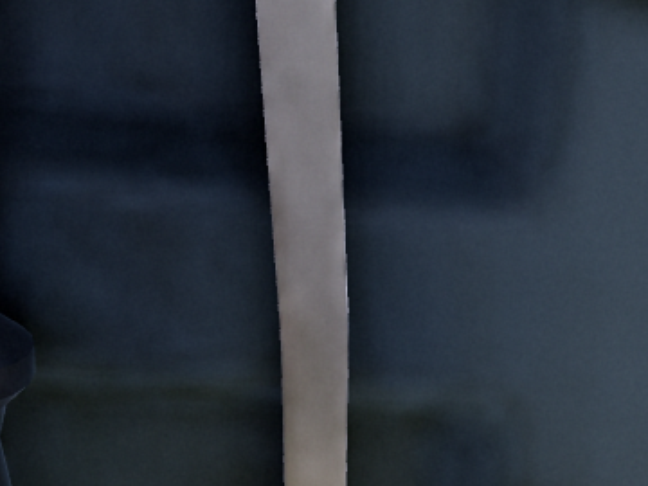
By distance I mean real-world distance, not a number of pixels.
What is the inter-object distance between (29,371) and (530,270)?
0.224 ft

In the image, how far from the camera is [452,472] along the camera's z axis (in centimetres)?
12.4

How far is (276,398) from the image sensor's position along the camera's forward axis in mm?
123

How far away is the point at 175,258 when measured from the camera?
110 millimetres

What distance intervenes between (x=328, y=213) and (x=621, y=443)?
0.189 ft

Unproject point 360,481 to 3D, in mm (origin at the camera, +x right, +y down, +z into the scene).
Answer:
(6, 39, 128)

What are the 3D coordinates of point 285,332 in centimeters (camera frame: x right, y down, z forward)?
(-0.5, 1.2, 10.7)

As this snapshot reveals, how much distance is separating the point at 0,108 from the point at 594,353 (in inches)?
3.60

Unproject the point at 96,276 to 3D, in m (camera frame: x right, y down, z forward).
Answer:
(-0.031, 0.005, 0.111)

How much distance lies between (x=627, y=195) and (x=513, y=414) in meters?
0.036

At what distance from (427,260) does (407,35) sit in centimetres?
3.2

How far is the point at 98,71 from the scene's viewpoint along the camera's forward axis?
0.112 metres

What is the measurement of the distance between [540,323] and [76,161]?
0.069 metres

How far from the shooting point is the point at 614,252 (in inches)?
4.20

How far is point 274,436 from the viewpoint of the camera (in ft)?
0.415

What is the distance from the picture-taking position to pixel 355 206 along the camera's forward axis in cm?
10.7

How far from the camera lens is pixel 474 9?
0.107 m

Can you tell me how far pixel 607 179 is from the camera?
0.104m
